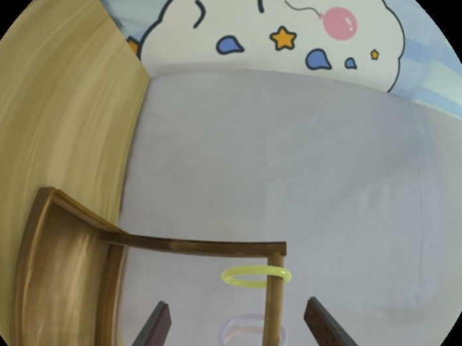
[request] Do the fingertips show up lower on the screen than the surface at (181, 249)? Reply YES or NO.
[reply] YES.
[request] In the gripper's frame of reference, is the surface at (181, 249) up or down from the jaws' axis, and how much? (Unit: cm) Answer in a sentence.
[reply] The up/down move of the end effector in its own frame that lines it up with the surface at (181, 249) is 1.6 cm up.
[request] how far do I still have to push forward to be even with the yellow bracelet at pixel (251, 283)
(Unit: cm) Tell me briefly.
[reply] 9.3 cm from the fingertips.
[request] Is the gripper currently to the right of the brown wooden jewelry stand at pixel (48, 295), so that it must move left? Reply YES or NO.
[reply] YES
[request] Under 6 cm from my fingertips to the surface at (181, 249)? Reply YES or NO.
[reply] NO
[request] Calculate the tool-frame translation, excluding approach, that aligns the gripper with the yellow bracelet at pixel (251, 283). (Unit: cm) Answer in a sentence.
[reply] Move 2.2 cm to the right and 2.9 cm down.
